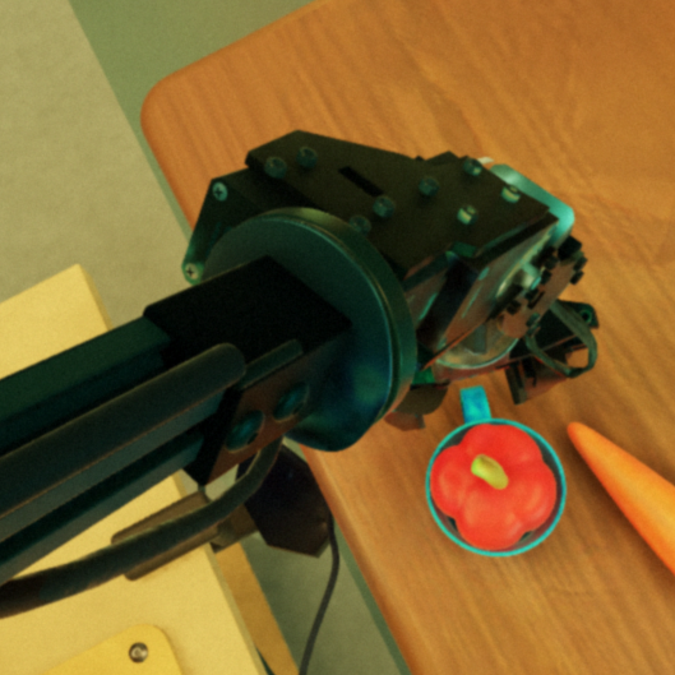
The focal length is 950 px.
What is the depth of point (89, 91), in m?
1.374
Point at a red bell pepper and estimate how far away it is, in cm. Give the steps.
Position in the image: (488, 482)
Endpoints: (460, 441), (530, 530)
Apparent size = √((530 - 460)² + (530 - 441)²) = 113 px
True size ≈ 4.3 cm
Distance = focal length × true size / apparent size = 950 × 4.3 / 113 = 36.2 cm
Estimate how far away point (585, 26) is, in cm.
49.1
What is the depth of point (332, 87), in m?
0.502
